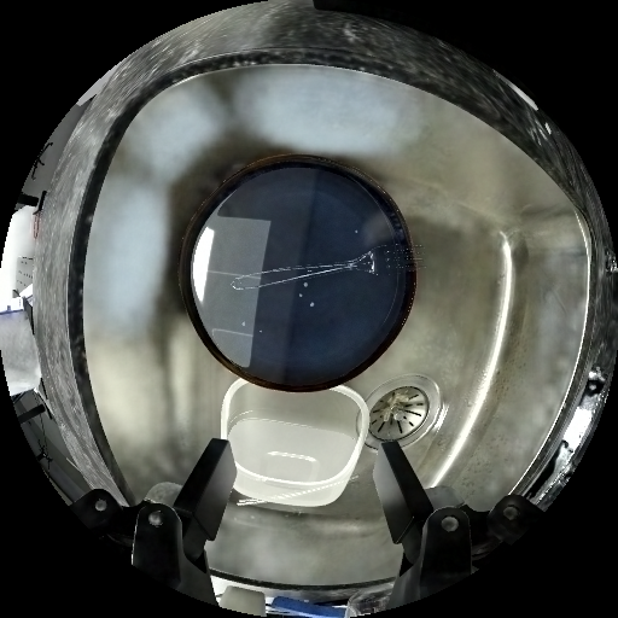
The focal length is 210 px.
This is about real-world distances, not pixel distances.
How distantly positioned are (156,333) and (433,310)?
0.937 feet

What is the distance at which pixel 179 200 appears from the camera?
15.7 centimetres

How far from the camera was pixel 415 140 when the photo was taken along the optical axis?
0.364 feet

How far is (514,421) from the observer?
142 mm

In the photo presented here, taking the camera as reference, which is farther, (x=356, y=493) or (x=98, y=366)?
(x=356, y=493)

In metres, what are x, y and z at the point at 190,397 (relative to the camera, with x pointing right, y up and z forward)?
(-0.141, -0.105, 0.213)

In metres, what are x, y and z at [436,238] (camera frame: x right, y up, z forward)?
(0.141, 0.078, 0.200)

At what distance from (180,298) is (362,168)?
0.221 metres

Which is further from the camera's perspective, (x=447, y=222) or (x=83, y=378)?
(x=447, y=222)

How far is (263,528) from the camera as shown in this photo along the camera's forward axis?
221mm

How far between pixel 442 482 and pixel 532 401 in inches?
7.85

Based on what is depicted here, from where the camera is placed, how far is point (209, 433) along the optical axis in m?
0.227

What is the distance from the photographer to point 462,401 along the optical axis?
0.220 metres

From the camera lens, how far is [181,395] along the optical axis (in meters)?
0.205

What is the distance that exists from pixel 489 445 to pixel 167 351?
40.2 centimetres

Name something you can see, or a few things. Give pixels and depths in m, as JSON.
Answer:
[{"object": "clear fork", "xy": [375, 256], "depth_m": 0.169}, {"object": "sink strainer", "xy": [404, 407], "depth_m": 0.248}, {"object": "dark blue plate", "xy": [351, 324], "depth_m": 0.185}]

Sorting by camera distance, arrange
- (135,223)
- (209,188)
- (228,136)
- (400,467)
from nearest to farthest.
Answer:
(400,467) → (135,223) → (228,136) → (209,188)

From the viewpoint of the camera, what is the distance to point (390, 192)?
18.7 cm
